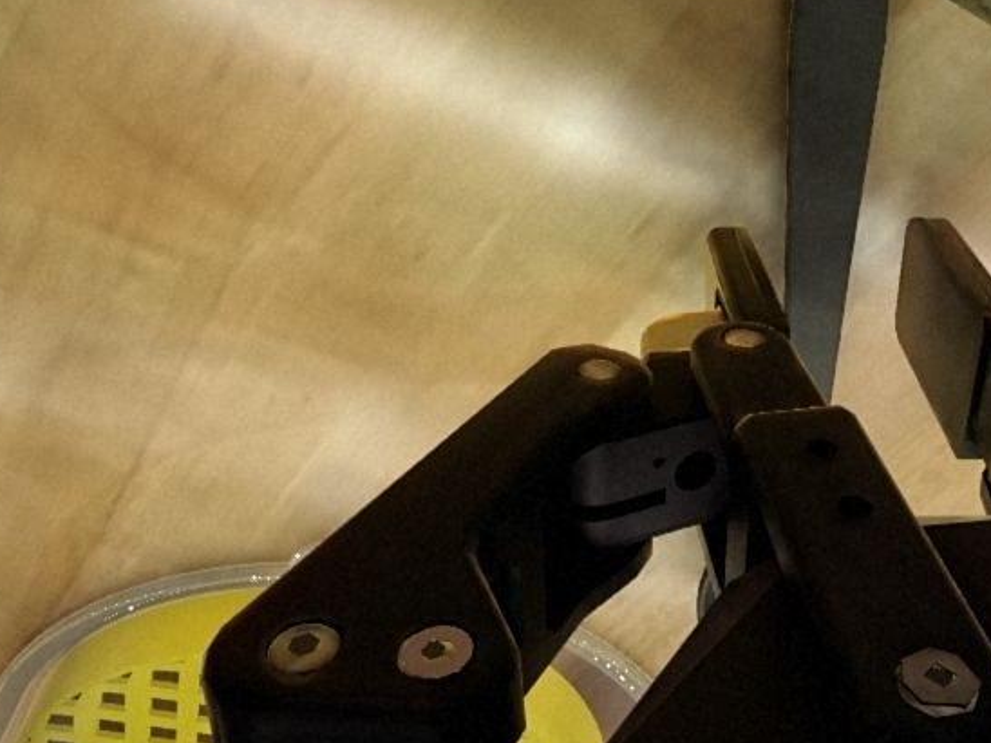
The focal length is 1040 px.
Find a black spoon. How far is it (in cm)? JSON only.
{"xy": [814, 308], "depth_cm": 17.1}
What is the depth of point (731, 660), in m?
0.082
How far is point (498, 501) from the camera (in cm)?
9.5
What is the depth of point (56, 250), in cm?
17.5
